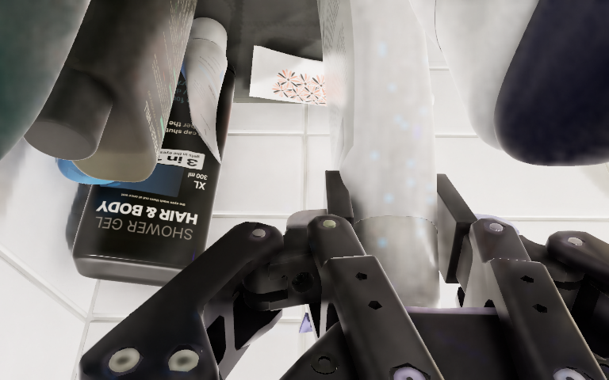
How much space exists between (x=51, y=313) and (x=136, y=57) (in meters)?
0.149

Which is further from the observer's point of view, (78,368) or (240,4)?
(240,4)

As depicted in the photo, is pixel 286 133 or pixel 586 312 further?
pixel 286 133

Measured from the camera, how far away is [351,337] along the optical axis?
0.272 feet

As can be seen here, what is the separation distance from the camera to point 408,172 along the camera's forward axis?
0.142m

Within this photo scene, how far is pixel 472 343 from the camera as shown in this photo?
0.294ft

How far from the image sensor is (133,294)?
30.1cm

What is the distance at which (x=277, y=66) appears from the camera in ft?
1.092

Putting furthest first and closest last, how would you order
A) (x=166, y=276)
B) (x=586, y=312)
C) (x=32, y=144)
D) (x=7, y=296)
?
(x=166, y=276) > (x=7, y=296) > (x=32, y=144) > (x=586, y=312)

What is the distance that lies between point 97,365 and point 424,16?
0.087 meters

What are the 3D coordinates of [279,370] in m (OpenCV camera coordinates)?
(-0.015, 0.106, 0.276)

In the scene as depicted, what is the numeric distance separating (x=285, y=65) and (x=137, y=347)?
274 mm

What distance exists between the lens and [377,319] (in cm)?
8.5

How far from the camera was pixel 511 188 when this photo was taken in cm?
34.4

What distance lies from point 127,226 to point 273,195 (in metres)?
0.113

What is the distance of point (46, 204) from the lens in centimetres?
24.3

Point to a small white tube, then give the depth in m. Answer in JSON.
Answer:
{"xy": [211, 43], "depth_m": 0.300}

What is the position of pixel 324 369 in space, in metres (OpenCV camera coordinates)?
(0.004, 0.031, 0.082)
